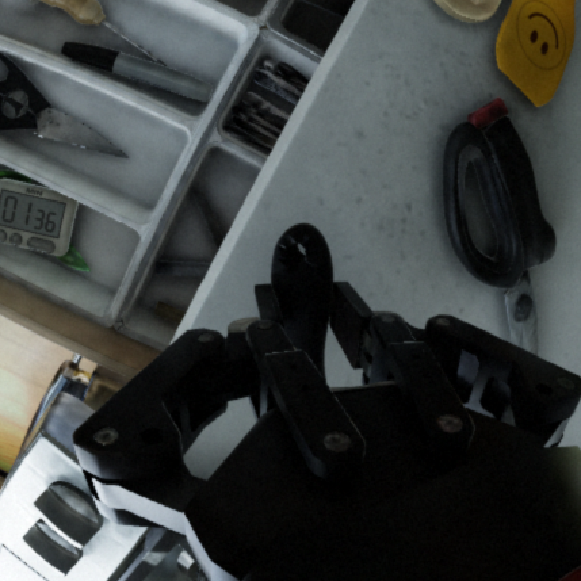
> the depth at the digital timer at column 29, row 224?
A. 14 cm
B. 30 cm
B
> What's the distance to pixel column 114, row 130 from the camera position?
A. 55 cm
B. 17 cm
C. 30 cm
C
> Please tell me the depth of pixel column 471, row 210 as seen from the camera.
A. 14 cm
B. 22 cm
B
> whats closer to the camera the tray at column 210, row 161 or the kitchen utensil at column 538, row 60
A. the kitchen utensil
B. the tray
A
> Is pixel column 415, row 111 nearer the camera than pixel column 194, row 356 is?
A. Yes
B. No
B
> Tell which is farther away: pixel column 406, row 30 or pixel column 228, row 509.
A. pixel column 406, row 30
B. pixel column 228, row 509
A
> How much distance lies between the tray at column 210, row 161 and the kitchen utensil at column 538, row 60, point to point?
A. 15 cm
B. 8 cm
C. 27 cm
C
